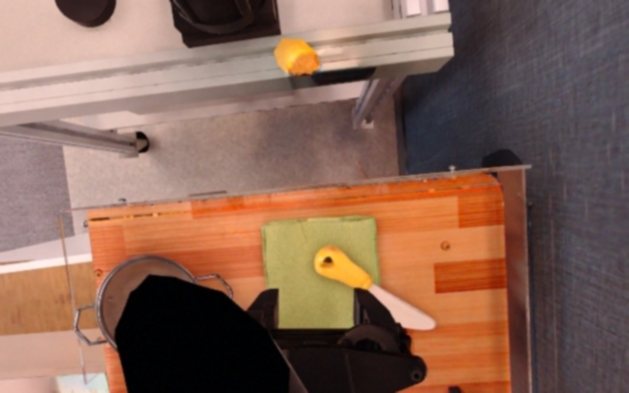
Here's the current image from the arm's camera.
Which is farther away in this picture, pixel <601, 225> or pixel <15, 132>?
Pixel <15, 132> is the farther one.
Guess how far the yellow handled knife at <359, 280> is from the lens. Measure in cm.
Maybe 25 cm.
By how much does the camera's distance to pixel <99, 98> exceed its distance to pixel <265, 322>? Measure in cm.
That's about 13 cm.
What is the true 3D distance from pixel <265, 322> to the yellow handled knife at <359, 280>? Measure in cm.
approx 12 cm
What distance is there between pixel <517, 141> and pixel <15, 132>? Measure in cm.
Around 73 cm, point to point.
